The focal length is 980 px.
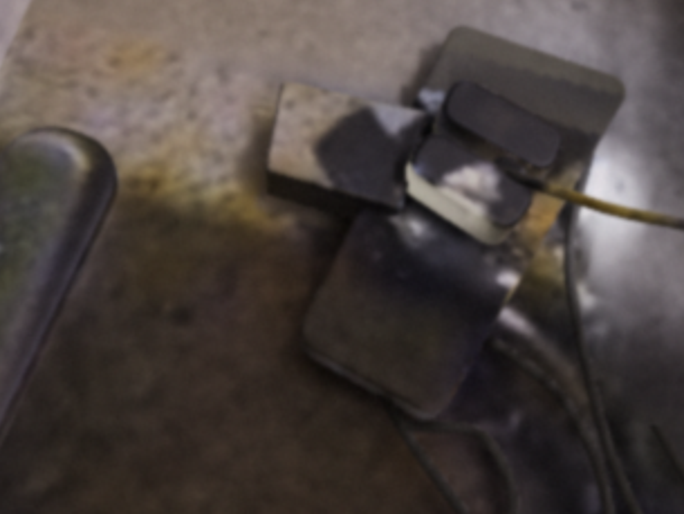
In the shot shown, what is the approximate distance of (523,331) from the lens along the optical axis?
2.062 feet

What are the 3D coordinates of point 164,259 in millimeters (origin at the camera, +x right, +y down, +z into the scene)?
(-110, 0, 626)

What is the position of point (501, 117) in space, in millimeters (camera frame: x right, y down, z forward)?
(96, -84, 583)

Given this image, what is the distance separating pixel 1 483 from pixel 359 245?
24.3cm

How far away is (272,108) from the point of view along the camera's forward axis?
2.151 ft

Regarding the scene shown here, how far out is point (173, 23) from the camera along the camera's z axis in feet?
2.187

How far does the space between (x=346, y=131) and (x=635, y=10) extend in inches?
10.00

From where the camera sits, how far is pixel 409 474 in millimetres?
603

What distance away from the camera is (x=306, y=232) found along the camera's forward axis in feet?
2.086

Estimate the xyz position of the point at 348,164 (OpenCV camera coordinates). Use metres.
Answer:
(0.004, -0.056, 0.595)

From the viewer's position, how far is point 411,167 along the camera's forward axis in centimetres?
57.5

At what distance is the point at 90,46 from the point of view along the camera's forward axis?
2.161ft

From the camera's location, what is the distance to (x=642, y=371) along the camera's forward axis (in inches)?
24.67

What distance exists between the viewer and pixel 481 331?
1.938 ft
